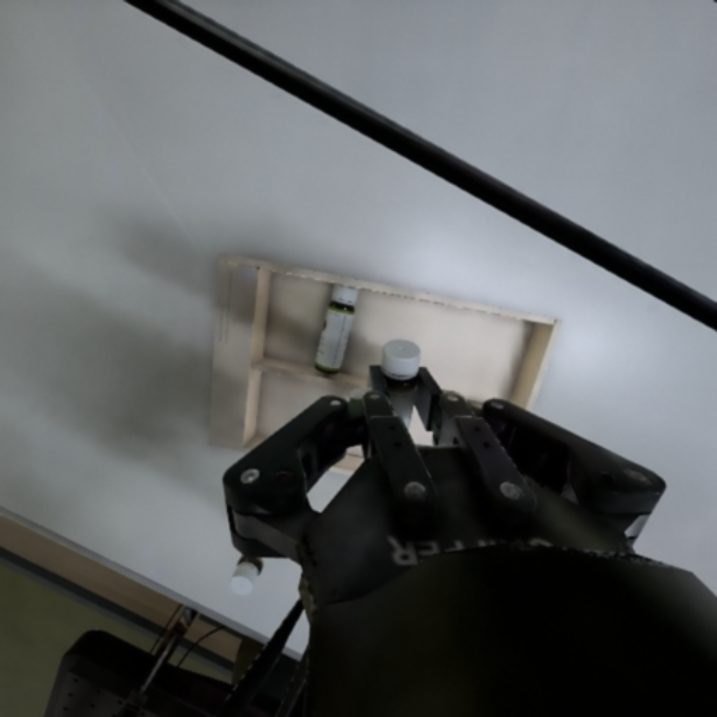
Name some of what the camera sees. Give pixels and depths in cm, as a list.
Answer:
- white bottle [338,317]: 23.7 cm

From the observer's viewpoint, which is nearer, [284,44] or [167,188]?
[284,44]

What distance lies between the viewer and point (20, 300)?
28.9 cm

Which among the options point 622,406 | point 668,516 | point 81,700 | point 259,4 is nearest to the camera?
point 259,4

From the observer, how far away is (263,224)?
25.1cm

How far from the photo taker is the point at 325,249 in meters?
0.251

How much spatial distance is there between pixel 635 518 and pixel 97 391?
1.412ft

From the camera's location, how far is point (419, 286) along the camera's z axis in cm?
25.1

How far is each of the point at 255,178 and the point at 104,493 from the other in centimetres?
39.8

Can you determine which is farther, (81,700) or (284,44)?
(81,700)

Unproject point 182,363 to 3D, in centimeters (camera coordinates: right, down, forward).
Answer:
(-18.2, 0.5, 28.9)

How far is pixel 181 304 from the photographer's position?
27.5 cm

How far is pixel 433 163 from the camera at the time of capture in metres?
0.323

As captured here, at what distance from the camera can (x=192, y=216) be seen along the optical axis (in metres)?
0.255

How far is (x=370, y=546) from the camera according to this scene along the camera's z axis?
64 mm

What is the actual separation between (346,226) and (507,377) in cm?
20.2

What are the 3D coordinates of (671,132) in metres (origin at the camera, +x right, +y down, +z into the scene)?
(0.236, -0.171, 0.210)

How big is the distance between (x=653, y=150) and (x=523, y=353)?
0.177 meters
